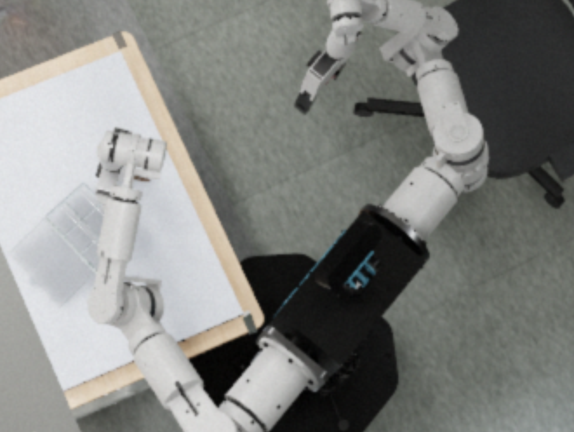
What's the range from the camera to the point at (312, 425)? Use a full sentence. The camera sees the point at (312, 425) at a depth of 4.32 m.
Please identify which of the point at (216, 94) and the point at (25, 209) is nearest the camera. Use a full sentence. Checking the point at (216, 94) against the point at (25, 209), the one with less depth is the point at (25, 209).
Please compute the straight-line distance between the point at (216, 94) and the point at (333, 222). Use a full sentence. The 3D distance between the point at (216, 94) and the point at (333, 222) comes to 0.49 m.
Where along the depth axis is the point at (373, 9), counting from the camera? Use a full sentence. Seen from the camera, the point at (373, 9) lies at a depth of 3.66 m.
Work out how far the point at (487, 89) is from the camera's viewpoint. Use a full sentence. In this image, the depth of the point at (487, 89) is roughly 4.36 m.
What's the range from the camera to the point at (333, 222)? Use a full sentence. The estimated depth of the point at (333, 222) from the camera is 4.72 m.
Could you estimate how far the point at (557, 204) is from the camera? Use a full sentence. From the viewpoint of this photo, the point at (557, 204) is 4.78 m away.
